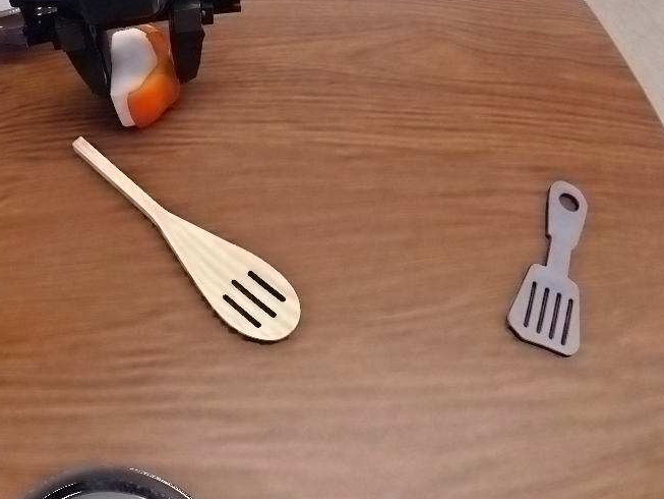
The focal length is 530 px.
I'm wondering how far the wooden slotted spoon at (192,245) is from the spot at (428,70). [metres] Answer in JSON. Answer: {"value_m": 0.177}
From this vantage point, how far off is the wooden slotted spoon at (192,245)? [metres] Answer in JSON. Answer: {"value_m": 0.218}
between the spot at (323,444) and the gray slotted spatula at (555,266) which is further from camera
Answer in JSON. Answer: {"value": "gray slotted spatula at (555,266)"}
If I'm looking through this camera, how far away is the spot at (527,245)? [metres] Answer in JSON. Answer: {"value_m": 0.249}
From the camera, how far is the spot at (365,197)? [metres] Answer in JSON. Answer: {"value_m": 0.248}
